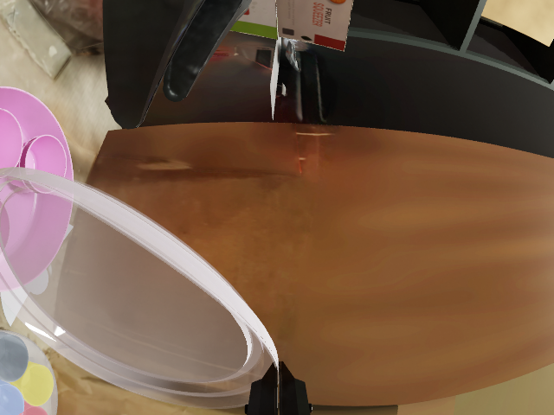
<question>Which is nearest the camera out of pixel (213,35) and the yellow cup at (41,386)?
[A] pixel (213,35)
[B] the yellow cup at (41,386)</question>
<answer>A</answer>
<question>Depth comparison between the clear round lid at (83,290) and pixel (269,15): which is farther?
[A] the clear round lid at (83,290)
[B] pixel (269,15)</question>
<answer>B</answer>
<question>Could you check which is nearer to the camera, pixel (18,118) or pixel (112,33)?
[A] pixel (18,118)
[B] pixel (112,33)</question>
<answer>B</answer>
